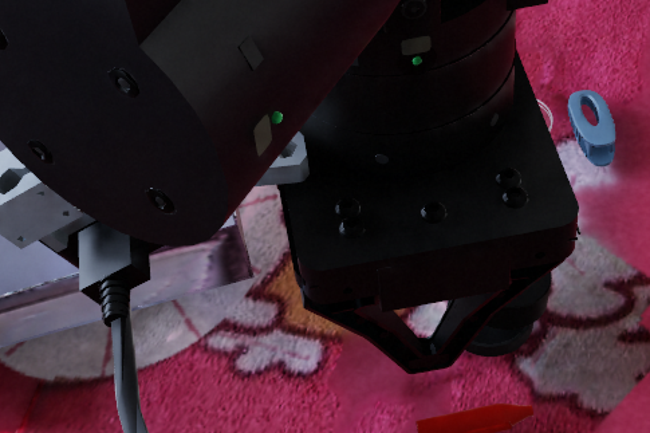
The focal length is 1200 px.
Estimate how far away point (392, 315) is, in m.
0.344
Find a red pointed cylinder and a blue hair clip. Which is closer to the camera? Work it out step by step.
Red pointed cylinder: pixel (496, 414), depth ≈ 41.1 cm
Blue hair clip: pixel (594, 138), depth ≈ 46.9 cm
Compare the depths: 41.1 < 46.9
Answer: red pointed cylinder
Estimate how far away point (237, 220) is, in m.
0.452
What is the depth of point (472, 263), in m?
0.275
